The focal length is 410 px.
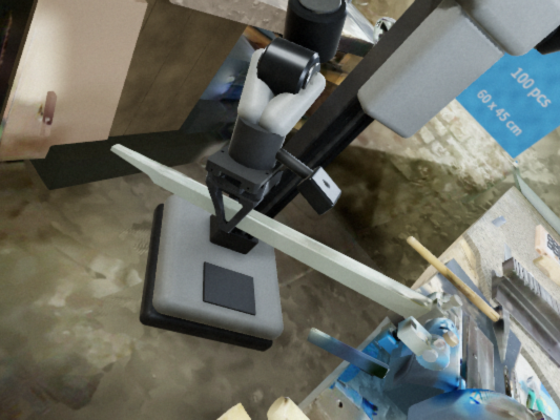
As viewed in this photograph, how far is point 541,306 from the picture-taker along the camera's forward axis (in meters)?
0.859

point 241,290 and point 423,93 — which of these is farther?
point 241,290

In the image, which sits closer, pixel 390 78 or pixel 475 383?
pixel 475 383

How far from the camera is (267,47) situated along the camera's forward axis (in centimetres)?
42.2

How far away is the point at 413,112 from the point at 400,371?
0.664m

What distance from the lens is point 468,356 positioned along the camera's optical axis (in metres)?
0.512

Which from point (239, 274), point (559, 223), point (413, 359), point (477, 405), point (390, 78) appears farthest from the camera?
point (559, 223)

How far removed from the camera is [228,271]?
55.11 inches

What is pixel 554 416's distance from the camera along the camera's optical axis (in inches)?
29.24

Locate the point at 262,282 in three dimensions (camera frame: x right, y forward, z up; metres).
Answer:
(-0.065, 1.479, -0.263)

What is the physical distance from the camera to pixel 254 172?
1.458ft

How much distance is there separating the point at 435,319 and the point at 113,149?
0.442 metres

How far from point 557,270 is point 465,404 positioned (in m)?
0.987

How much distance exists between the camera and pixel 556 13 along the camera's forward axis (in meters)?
0.806

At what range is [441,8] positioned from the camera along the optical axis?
34.06 inches

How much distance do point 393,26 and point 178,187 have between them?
799 millimetres

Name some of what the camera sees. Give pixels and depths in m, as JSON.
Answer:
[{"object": "grooved steel anvil block", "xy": [520, 306], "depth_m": 0.888}, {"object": "hammer", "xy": [501, 333], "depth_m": 0.730}, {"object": "green handled pliers", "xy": [532, 381], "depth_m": 0.750}]

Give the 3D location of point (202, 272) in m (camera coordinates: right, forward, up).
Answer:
(-0.255, 1.333, -0.204)
